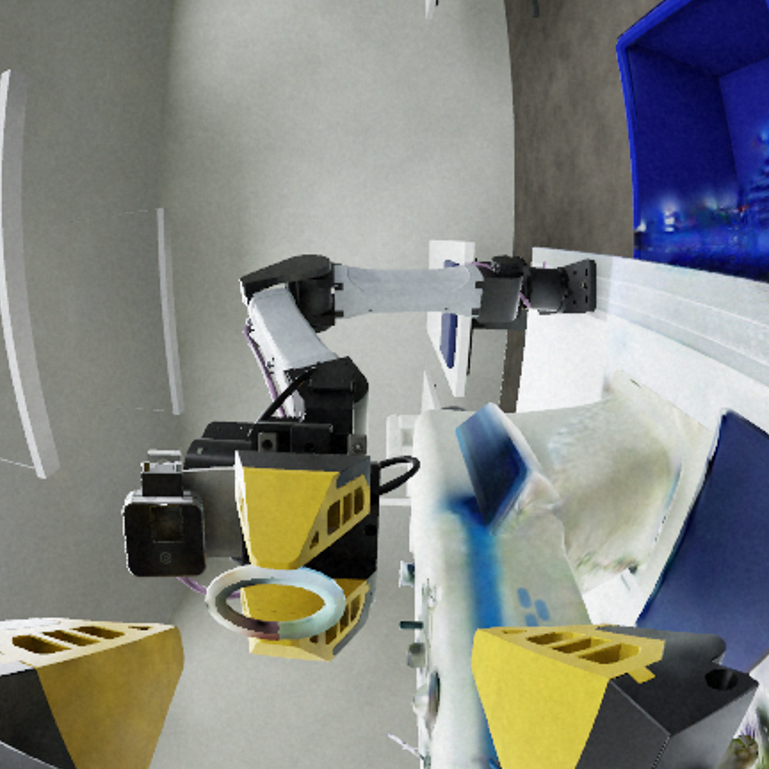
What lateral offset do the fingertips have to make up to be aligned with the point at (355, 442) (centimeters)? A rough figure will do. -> I'd say 1 centimeter to the right.
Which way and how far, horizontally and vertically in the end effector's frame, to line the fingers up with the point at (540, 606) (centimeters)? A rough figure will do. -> The gripper should go 11 centimeters to the right and 4 centimeters down.
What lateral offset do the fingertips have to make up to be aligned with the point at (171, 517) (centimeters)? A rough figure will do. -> I'd say 8 centimeters to the left.
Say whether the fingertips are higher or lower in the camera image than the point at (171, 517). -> In the camera image, the fingertips appear lower than the point at (171, 517).
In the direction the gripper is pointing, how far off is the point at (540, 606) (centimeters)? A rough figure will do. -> Around 9 centimeters forward.
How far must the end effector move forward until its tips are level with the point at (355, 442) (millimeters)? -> I'd say 108 millimeters.
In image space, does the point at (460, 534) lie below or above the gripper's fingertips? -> The point at (460, 534) appears above the gripper's fingertips in the picture.
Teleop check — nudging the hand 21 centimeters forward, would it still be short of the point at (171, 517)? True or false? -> false
